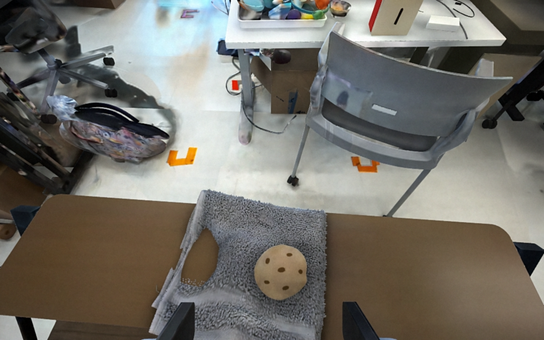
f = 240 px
Is it the side chair at (x=414, y=116) or the point at (x=161, y=256) that's closer to the camera? Format: JSON
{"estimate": "point at (x=161, y=256)"}
Is it the point at (x=166, y=282) or the beige toy at (x=279, y=273) that's closer to the camera? Format: JSON
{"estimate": "beige toy at (x=279, y=273)"}
Is it the point at (x=502, y=339) or the point at (x=375, y=186) that's closer to the camera? Format: JSON
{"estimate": "point at (x=502, y=339)"}
How far do you reckon the point at (x=375, y=186) is from the side chair at (x=414, y=116)? Answer in m. Format: JSON
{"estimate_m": 0.64}
